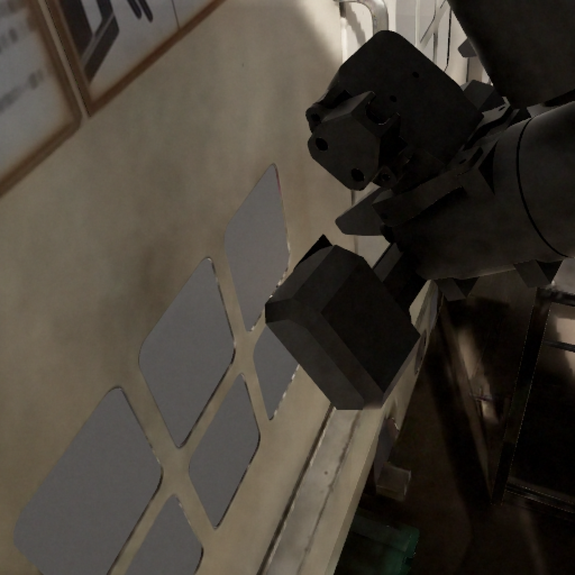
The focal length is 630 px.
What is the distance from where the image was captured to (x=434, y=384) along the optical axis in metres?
1.66

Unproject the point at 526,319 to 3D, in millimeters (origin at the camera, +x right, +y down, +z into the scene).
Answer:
(676, 91, 1779)

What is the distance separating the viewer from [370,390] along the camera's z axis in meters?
0.25

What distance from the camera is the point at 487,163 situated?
23.4 centimetres

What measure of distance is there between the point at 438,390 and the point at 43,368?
1.50 metres

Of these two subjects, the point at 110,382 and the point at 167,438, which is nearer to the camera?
the point at 110,382

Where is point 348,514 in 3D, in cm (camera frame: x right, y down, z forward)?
(11.1, 41.3, 114.2)

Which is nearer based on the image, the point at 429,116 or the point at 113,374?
the point at 429,116

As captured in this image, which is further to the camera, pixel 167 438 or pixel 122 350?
pixel 167 438

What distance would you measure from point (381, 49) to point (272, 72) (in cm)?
13.7

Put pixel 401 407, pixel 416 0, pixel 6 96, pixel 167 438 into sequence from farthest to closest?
pixel 401 407 → pixel 416 0 → pixel 167 438 → pixel 6 96

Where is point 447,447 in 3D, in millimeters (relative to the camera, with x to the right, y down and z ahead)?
(389, 389, 1526)

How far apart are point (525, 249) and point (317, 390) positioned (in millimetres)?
385

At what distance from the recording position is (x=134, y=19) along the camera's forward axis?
0.26 metres

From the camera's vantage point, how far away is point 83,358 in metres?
0.27

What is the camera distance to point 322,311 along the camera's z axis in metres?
0.24

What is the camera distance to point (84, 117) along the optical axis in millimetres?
241

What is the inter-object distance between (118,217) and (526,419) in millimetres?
1487

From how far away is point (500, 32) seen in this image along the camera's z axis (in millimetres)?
192

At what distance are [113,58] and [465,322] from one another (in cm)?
166.3

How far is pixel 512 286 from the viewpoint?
1.87 meters

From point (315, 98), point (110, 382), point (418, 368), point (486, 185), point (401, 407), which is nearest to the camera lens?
point (486, 185)

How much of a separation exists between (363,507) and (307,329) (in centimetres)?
131.4
